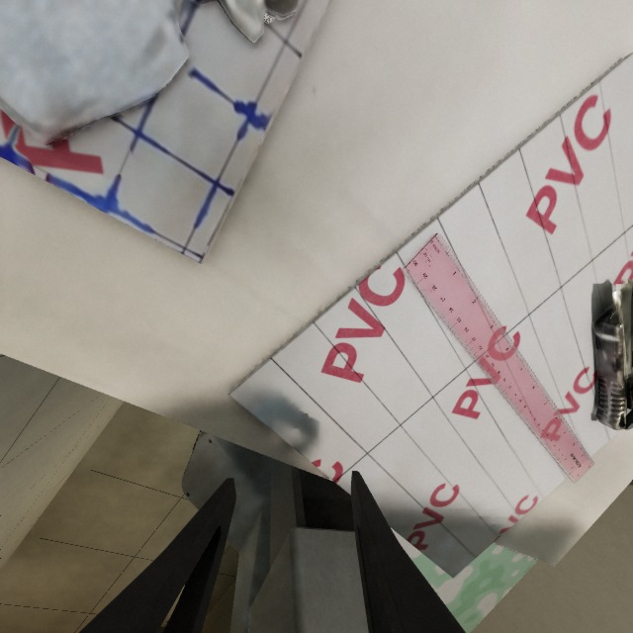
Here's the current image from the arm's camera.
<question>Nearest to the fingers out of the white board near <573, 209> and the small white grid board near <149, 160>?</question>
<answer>The small white grid board.</answer>
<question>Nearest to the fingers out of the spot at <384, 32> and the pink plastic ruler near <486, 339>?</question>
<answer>The pink plastic ruler.</answer>
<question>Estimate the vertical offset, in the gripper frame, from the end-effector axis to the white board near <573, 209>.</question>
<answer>Up: 13.4 cm.</answer>
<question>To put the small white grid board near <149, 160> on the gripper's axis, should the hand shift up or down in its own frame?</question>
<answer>Up.</answer>
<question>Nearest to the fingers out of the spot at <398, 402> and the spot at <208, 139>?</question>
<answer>The spot at <398, 402>.</answer>
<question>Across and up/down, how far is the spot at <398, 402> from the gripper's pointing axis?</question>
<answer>Right: 6.6 cm, then up: 1.0 cm.</answer>
